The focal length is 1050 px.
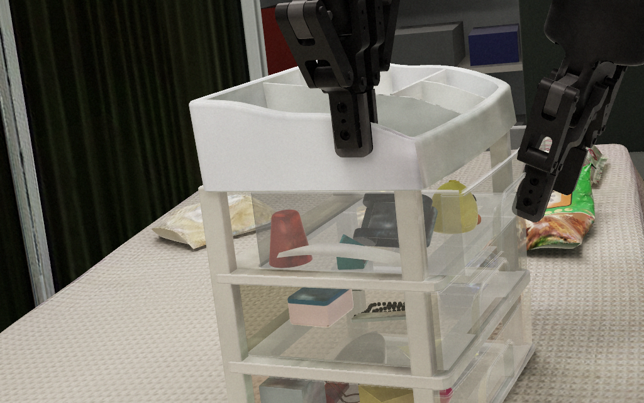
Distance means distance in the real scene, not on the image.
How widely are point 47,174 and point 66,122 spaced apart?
0.093m

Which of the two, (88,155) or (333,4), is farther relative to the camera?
(88,155)

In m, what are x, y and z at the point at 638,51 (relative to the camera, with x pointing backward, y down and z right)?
(-0.689, -0.098, 0.207)

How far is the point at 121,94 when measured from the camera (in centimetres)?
180.4

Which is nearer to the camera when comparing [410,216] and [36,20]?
[410,216]

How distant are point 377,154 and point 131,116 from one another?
1.263m

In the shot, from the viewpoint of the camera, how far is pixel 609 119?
2569mm

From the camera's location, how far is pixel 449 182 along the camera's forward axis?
28.24 inches

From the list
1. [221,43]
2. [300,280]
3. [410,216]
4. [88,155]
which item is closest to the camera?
[410,216]

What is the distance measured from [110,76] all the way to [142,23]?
0.409 feet

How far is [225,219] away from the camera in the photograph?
0.684 meters

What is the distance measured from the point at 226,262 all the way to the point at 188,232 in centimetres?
56.4

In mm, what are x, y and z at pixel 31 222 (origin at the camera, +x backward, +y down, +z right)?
(-1638, 33, -452)

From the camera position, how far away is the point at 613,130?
2.573 m

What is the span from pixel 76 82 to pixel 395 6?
115.6 cm

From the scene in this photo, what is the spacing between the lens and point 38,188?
1643mm

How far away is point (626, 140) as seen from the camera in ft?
8.439

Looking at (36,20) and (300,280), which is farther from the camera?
(36,20)

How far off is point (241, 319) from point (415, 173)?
0.169m

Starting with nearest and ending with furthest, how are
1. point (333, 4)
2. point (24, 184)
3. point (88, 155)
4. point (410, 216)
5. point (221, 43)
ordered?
point (333, 4)
point (410, 216)
point (24, 184)
point (88, 155)
point (221, 43)

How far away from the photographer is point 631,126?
256.1 cm

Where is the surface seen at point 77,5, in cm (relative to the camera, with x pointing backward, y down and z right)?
(-170.9, -31.7, -39.6)

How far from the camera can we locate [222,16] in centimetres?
202.8
